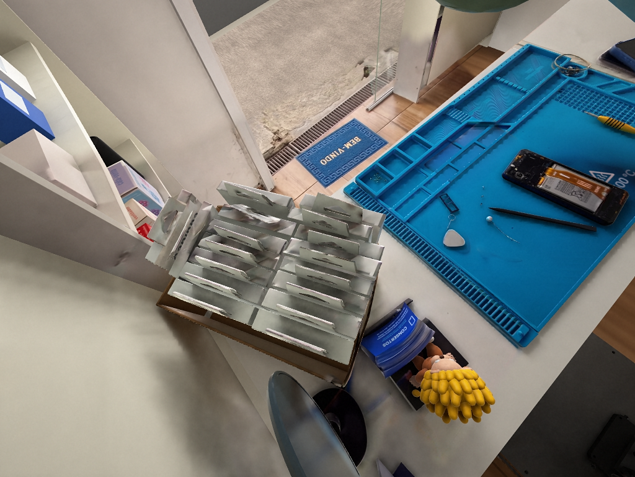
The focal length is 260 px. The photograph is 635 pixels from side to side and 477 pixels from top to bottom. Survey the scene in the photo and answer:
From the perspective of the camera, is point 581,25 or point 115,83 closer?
point 581,25

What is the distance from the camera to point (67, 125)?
0.499m

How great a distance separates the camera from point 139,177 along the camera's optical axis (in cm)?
76.9

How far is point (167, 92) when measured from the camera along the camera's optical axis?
1039 mm

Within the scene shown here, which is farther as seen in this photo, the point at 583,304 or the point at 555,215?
the point at 555,215

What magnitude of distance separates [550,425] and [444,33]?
2.058m

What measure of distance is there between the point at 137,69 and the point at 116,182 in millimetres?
526

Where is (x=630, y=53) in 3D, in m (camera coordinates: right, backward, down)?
(0.615, -0.505, -0.364)

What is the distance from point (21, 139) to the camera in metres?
0.394

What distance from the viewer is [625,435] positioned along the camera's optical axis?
2.522 ft

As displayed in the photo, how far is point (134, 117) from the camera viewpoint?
1020 millimetres

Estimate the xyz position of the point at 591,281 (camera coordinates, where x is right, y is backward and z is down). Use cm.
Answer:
(38.7, -36.2, 6.0)

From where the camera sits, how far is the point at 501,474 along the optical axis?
1.043m

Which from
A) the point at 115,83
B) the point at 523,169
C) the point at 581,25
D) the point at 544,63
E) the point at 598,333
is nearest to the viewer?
the point at 523,169

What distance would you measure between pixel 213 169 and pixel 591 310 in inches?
59.36

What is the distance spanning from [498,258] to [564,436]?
86.3cm

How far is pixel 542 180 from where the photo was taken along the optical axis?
1.392 feet

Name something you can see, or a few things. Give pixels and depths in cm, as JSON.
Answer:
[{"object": "phone accessory box", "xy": [221, 300], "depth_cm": 23.1}, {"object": "blue silicone repair mat", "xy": [454, 147], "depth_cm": 48.9}, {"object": "open black phone", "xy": [542, 179], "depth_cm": 42.5}, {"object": "dark round disc", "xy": [331, 428], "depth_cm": 24.4}]
